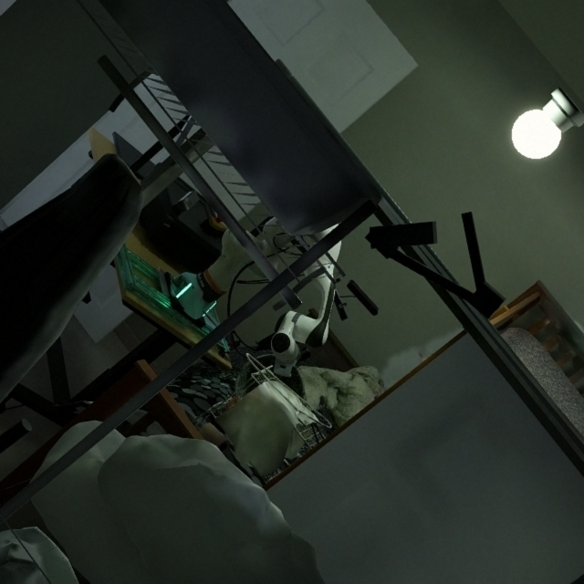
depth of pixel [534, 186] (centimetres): 598
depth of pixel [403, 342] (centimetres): 620
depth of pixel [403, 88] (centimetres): 611
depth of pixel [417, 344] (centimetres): 618
